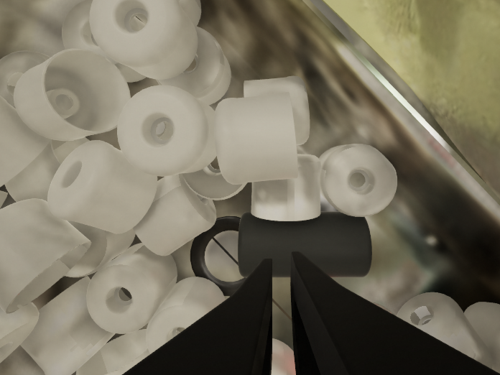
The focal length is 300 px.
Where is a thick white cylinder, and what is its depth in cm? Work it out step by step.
Location: (131, 271)
Opposite edges: (101, 267), (158, 307)
Apparent span = √((158 − 101)² + (307 − 267)²) = 70 px
Actual span ≈ 5.4 cm
Depth = focal length × actual span / apparent span = 300 × 5.4 / 70 = 23.1 cm
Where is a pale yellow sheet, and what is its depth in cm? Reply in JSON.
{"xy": [452, 47], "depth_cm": 12.2}
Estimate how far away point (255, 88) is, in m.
0.23
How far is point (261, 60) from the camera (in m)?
0.27
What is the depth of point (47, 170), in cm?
22.3
